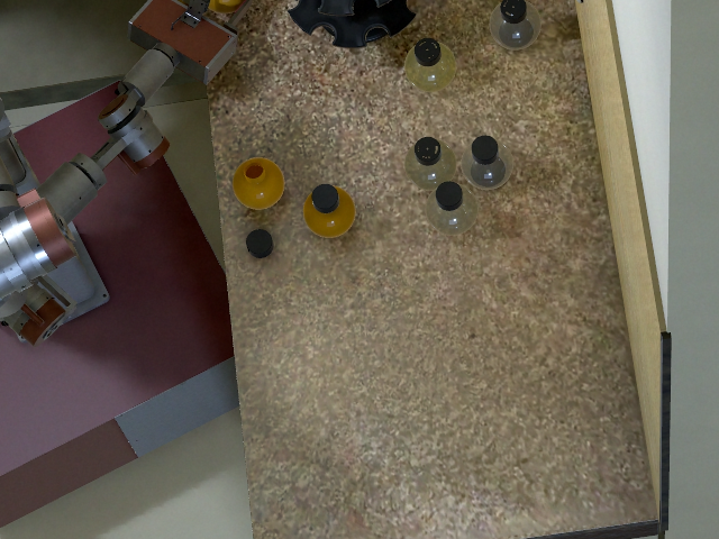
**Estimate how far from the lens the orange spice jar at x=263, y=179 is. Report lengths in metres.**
about 4.48 metres

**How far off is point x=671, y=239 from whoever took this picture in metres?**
about 3.16 metres

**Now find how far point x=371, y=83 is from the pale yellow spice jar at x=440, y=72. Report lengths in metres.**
about 0.13 metres

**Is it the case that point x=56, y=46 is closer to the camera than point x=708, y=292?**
no

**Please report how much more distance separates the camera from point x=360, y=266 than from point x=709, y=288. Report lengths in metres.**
about 1.17 metres

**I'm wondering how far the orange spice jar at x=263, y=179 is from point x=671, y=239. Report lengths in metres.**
about 1.41 metres

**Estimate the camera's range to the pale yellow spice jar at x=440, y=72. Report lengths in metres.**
about 4.52 metres

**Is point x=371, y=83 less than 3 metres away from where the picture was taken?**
no

